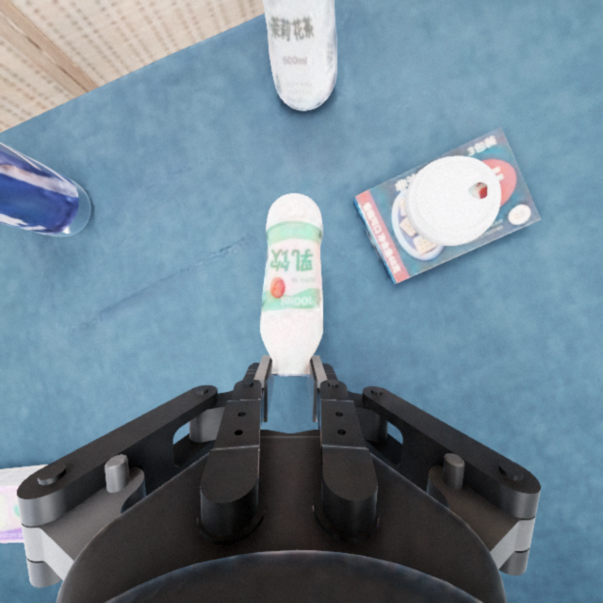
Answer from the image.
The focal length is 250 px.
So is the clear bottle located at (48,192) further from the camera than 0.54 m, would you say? No
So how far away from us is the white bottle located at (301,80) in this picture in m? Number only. 0.227
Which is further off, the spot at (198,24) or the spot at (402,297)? spot at (198,24)
